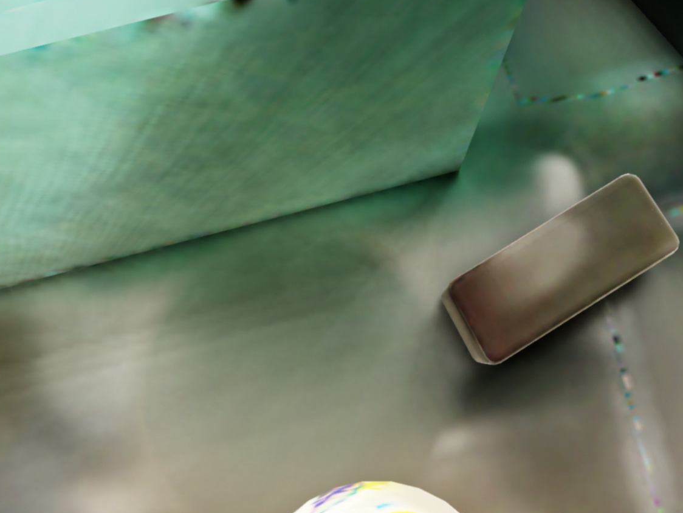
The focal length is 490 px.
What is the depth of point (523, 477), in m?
0.187
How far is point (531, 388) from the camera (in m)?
0.192
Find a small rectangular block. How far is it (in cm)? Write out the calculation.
Location: (607, 232)
Edge pixels: (459, 332), (657, 206)
Apparent size = sqrt((657 - 459)**2 + (332 - 206)**2) = 235 px
Actual size ~ 8.4 cm
Depth = focal length * actual size / apparent size = 490 * 8.4 / 235 = 17.5 cm
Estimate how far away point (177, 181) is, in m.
0.146
